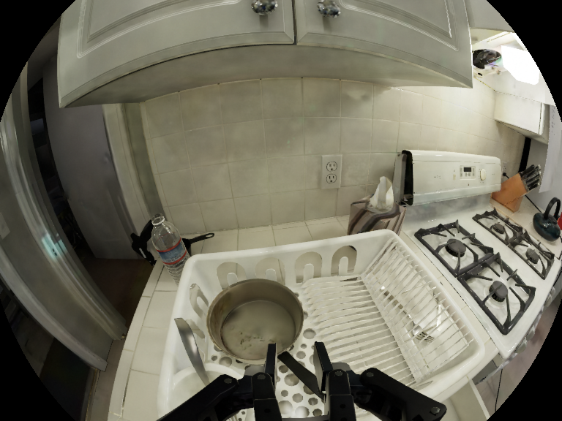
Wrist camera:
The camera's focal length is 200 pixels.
(1) How much farther from the viewer is the stove grate at (x=442, y=228) than the spot at pixel (x=390, y=16)? Answer in inches. Number only.
Solution: 15.7
(2) How much deeper does the white dish rack at (x=321, y=304) sit in the image than the spot at pixel (x=284, y=17)? Answer in inches. Number only.
Solution: 7.6
(3) Range to the spot at pixel (x=289, y=188)? Answer in inches. Number only.
Solution: 24.1
